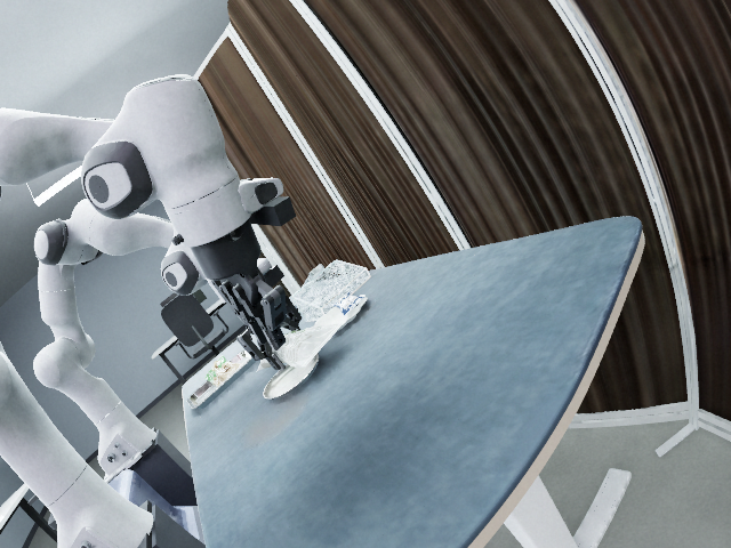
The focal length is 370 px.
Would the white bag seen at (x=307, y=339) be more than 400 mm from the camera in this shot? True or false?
true
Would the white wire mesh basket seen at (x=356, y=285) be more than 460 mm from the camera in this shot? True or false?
true
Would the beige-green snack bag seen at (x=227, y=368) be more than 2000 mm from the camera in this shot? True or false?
false
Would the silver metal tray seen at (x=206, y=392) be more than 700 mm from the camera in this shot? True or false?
true
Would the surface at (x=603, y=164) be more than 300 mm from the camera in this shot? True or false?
true
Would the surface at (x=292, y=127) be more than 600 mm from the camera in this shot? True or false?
true
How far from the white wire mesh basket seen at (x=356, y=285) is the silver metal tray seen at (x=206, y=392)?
543 mm
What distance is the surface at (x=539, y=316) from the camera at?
387 mm
